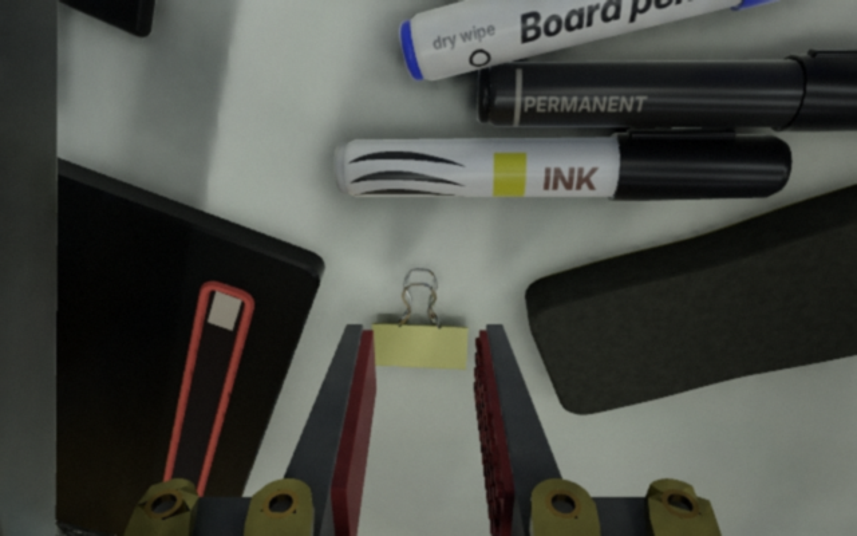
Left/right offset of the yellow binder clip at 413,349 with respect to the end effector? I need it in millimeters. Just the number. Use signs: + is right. -5
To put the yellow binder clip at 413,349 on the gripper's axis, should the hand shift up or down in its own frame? down
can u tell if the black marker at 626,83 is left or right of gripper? right
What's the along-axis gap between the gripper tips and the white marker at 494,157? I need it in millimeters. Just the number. 32
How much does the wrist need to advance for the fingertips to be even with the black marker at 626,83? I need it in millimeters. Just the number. 27
